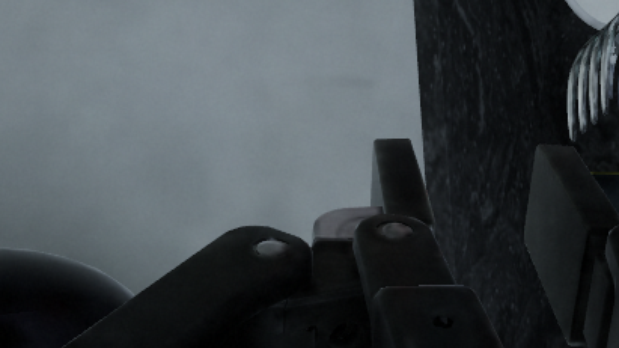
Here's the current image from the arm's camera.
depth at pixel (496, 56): 17.8 inches
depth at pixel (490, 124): 17.5 inches
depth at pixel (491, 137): 17.5 inches
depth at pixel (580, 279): 5.5 inches
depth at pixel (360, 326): 4.9 inches
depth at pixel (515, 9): 18.2 inches
